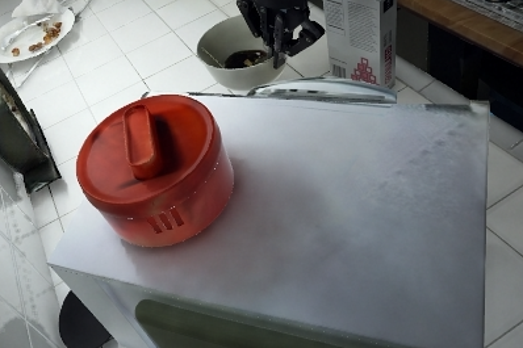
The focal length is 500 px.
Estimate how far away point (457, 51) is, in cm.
112.4
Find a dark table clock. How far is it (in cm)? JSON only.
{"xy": [15, 146], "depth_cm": 71.1}
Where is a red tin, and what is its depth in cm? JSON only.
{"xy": [136, 160], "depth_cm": 38.0}
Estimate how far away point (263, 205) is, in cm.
41.0
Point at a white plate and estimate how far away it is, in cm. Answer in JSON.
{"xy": [11, 42], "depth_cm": 113.7}
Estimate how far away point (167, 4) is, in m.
1.118
